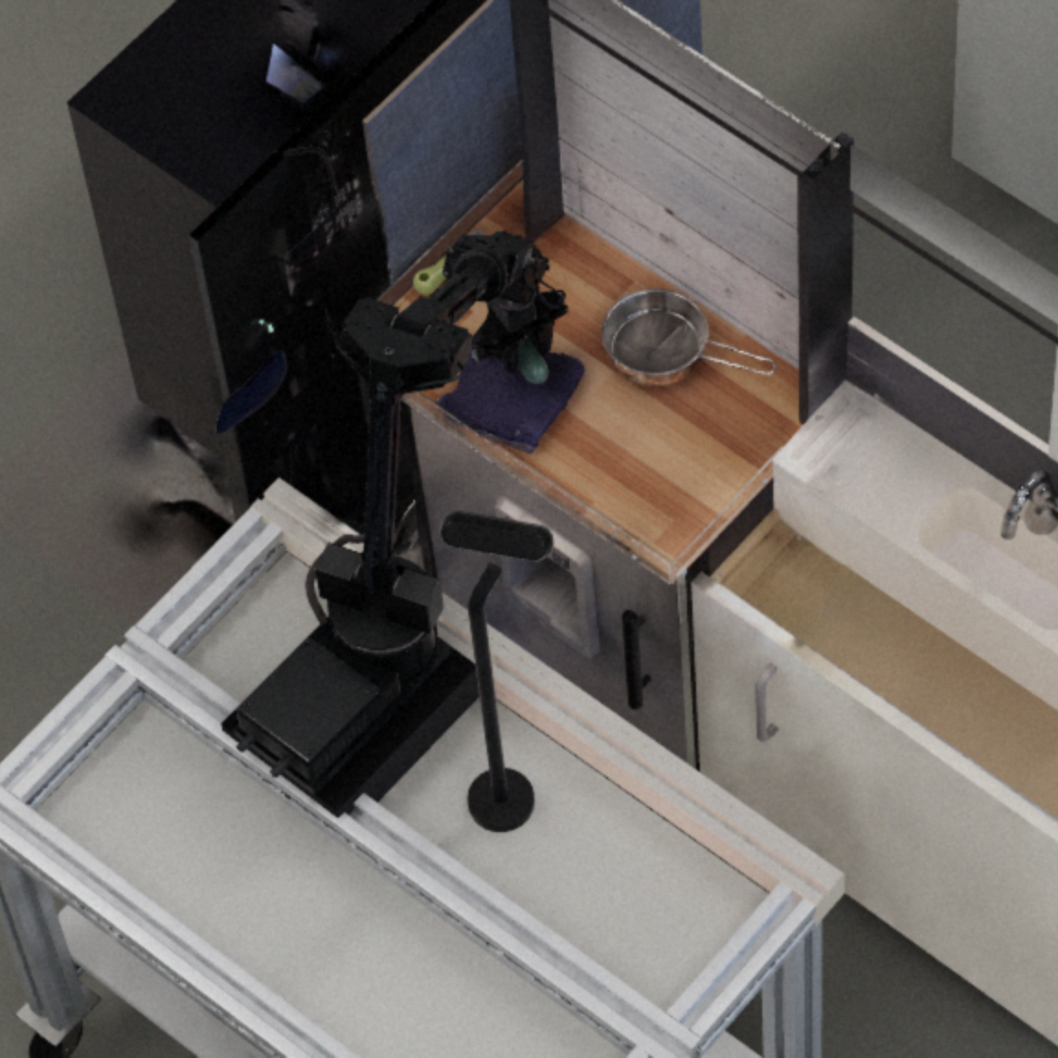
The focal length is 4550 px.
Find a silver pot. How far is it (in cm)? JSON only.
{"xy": [643, 320], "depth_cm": 426.7}
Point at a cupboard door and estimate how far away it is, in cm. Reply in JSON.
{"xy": [1005, 875], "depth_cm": 419.5}
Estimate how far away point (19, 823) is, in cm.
404.6
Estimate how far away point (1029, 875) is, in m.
4.157
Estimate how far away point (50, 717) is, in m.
4.087
